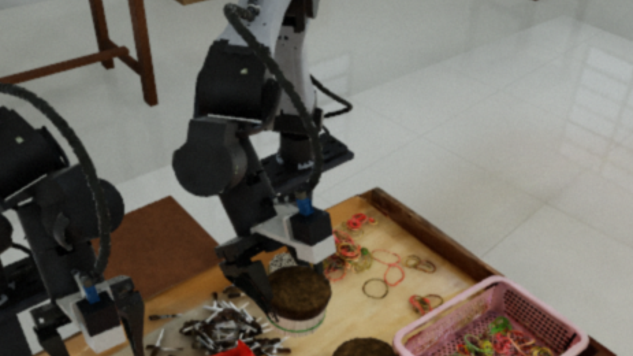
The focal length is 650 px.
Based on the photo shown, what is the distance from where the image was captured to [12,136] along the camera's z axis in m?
0.66

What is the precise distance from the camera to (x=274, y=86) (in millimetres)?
683

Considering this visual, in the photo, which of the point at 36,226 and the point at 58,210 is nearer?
the point at 58,210

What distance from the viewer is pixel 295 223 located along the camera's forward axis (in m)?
0.62

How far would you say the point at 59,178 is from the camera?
61.0 centimetres

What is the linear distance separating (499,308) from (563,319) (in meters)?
0.10

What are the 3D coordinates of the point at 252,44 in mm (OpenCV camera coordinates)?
(-56, -116, 572)

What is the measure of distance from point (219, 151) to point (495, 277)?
489 millimetres

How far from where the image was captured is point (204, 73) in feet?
2.23

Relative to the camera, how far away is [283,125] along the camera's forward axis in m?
1.09

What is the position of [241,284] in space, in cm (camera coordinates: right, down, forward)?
(-8.2, 11.6, 70.7)

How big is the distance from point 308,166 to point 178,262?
1.475 ft

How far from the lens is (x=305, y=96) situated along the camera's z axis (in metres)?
1.03

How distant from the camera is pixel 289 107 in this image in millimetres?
1054

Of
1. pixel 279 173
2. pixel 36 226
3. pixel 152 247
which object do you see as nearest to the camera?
pixel 36 226

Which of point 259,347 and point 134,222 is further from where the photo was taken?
point 134,222

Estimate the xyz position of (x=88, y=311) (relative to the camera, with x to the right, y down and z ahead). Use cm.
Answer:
(-20.8, 12.2, 59.8)

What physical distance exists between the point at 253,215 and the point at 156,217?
3.050 feet

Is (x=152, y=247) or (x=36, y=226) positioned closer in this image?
(x=36, y=226)

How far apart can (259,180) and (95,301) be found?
7.98 inches

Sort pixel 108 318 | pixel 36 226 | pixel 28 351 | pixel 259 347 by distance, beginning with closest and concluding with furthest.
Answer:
pixel 108 318 < pixel 36 226 < pixel 259 347 < pixel 28 351

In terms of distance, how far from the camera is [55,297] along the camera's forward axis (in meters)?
0.67

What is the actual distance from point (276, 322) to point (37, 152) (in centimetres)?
30.0
